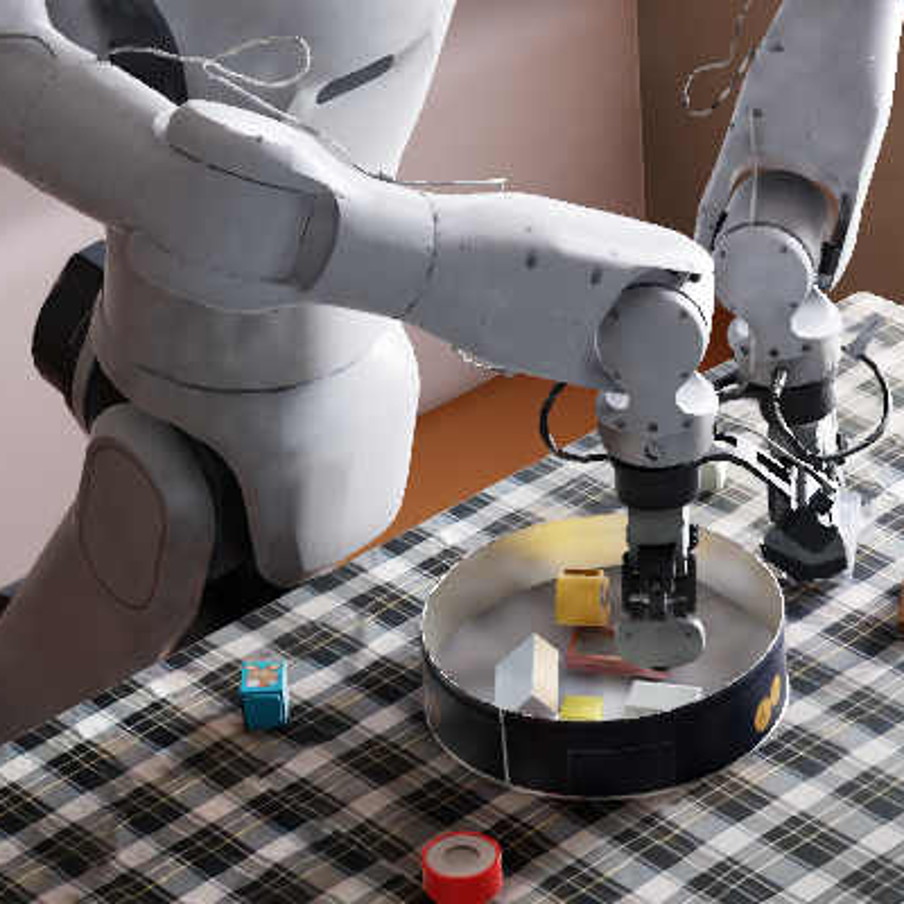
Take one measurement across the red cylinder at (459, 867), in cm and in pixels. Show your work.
Real span ~ 5.2 cm
Opposite edges: (422, 867), (501, 867)
Apparent span = 501 - 422 = 79 px
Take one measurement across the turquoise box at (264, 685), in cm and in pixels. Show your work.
Real span ~ 4.8 cm
Opposite edges: (264, 662), (264, 727)
Apparent span = 727 - 662 = 65 px
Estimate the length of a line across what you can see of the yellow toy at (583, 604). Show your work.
Real span ~ 4.2 cm
Opposite edges: (583, 569), (583, 626)
Apparent span = 626 - 569 = 57 px
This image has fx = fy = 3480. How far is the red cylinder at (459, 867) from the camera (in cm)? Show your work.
Depth = focal length * real span / apparent span = 3480 * 5.2 / 79 = 229.1 cm
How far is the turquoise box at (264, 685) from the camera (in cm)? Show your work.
Depth = focal length * real span / apparent span = 3480 * 4.8 / 65 = 257.0 cm
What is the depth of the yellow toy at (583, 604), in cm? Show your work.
Depth = focal length * real span / apparent span = 3480 * 4.2 / 57 = 256.4 cm
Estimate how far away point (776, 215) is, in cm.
243.5
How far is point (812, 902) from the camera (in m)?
2.25
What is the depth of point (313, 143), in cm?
213.7
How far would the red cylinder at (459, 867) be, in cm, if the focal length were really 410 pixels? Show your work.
Depth = focal length * real span / apparent span = 410 * 5.2 / 79 = 27.0 cm
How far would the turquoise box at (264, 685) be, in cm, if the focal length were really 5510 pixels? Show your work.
Depth = focal length * real span / apparent span = 5510 * 4.8 / 65 = 406.9 cm
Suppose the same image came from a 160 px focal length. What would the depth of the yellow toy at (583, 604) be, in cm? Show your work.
Depth = focal length * real span / apparent span = 160 * 4.2 / 57 = 11.8 cm
